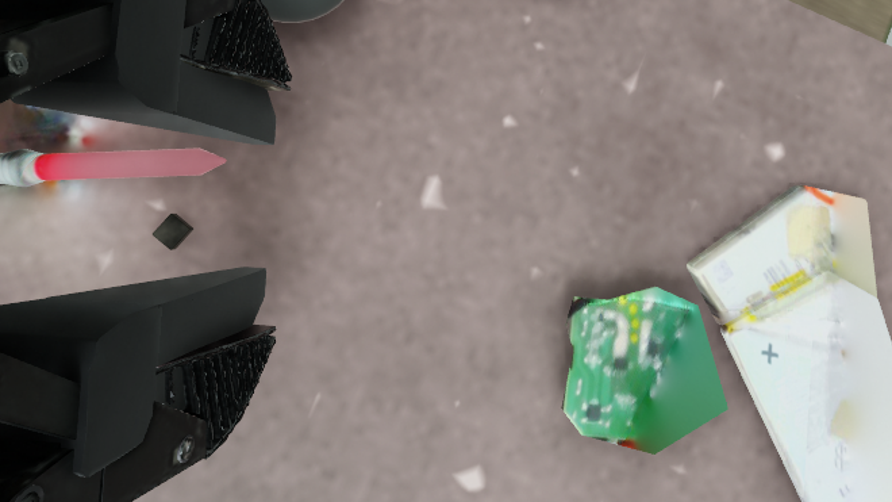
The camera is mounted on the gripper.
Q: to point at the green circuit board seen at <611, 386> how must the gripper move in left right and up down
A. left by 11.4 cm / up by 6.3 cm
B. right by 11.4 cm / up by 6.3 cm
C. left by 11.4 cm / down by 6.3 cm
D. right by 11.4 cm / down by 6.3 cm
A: D
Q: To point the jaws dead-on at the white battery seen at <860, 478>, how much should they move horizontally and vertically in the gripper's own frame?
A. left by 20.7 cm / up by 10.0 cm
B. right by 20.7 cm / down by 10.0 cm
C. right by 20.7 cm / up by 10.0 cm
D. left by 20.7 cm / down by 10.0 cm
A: B
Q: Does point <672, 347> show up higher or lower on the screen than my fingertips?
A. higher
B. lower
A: B
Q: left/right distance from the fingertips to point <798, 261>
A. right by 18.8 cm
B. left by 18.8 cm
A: A
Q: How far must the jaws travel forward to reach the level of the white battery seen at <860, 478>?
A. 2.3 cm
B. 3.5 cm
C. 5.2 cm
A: C
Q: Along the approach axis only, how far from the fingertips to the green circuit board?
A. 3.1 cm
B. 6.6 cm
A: A
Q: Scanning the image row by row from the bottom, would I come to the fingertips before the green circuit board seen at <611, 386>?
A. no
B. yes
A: A
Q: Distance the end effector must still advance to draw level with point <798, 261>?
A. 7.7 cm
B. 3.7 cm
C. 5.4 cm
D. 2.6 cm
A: C
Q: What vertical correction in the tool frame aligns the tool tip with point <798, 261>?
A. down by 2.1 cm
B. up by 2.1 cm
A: A
